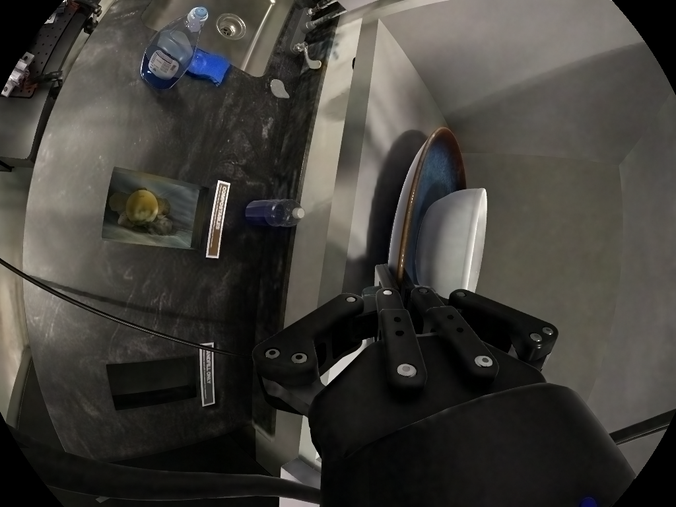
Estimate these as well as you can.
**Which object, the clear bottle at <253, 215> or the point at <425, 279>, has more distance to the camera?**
The clear bottle at <253, 215>

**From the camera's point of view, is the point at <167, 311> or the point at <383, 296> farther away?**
The point at <167, 311>

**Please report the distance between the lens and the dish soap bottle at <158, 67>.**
0.308 m

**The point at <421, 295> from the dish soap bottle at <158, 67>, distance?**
0.559 m

